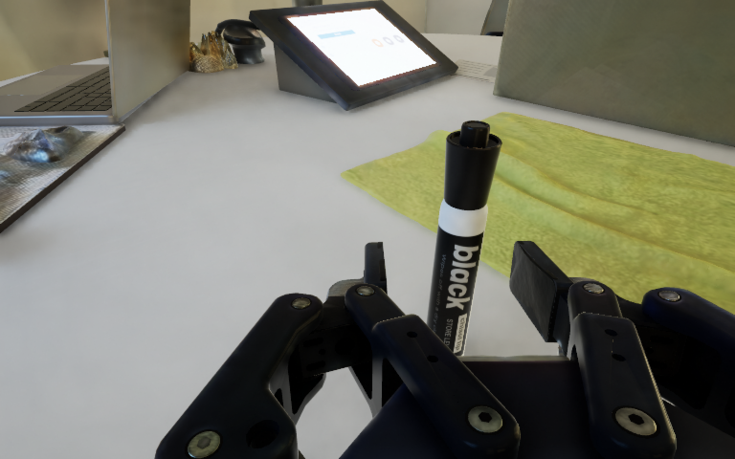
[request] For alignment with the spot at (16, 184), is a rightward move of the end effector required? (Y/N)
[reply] N
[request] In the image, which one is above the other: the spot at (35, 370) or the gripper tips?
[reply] In the image, the gripper tips are above the spot at (35, 370).
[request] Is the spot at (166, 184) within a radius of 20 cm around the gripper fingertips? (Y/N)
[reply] N
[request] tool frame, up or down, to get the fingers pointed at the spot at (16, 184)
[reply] You'd move down.
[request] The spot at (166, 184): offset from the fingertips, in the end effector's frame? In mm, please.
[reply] It's 205 mm left, 21 mm down and 207 mm forward.
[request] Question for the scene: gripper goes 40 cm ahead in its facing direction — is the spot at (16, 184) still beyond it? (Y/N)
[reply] N
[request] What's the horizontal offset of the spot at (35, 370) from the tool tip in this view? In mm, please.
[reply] Best guess: 188 mm left.
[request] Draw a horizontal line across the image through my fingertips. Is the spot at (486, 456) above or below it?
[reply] In the image, the spot at (486, 456) is below the fingertips.
